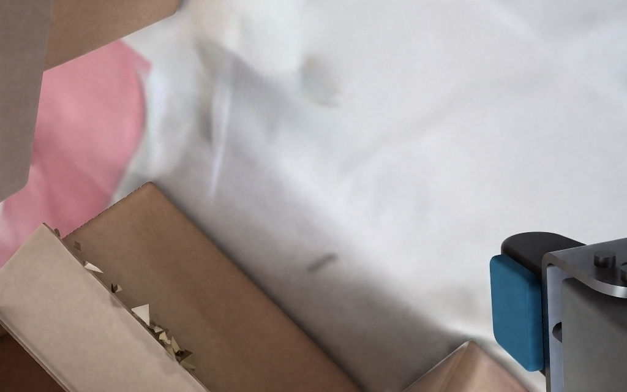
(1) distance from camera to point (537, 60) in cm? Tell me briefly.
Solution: About 32.8 cm from the camera.
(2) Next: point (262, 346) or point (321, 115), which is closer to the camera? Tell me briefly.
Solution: Point (321, 115) is closest.
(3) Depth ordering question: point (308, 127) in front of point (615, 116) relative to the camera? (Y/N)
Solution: N.
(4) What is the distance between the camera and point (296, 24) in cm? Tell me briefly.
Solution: Somewhere near 38.2 cm.
